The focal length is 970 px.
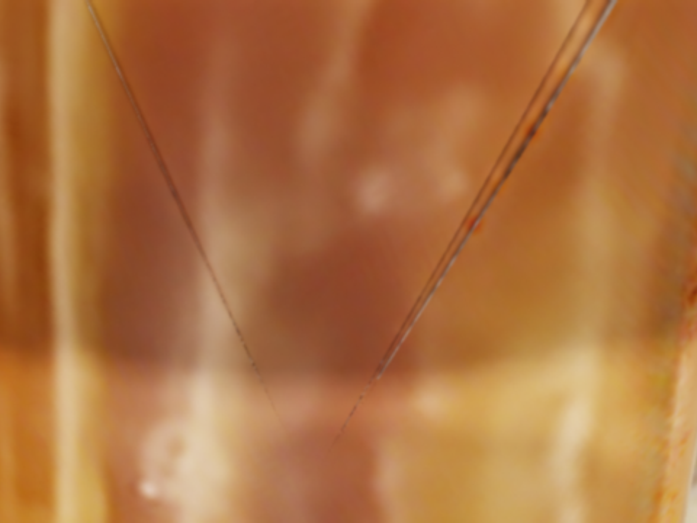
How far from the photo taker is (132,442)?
0.227ft

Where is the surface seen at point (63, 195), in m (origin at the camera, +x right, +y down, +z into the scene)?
(-0.019, -0.004, 0.064)

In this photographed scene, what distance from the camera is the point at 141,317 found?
66mm

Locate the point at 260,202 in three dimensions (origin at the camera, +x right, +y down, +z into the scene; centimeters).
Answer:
(-0.6, -0.4, 6.2)

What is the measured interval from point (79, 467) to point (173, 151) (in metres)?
0.03

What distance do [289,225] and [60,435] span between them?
24 millimetres

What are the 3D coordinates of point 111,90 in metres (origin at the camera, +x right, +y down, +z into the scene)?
(-0.015, -0.011, 0.061)

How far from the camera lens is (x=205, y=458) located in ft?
0.23

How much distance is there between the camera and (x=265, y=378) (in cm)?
6.6

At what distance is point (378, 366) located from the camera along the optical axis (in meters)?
0.07

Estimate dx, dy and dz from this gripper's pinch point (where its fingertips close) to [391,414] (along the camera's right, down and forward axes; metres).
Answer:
(0.004, 0.001, -0.008)

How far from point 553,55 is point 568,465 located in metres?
0.03

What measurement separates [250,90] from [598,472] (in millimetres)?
38

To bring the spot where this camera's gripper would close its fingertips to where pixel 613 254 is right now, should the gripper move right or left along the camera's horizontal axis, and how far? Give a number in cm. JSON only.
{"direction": "right", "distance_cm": 1.9}

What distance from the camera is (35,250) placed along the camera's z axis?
66 mm

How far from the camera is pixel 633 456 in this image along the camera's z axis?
7.3cm

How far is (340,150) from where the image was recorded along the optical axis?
6.2 centimetres

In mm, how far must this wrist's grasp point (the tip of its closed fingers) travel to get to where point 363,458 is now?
8

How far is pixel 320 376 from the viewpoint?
0.07 metres

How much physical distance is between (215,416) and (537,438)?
0.076 feet
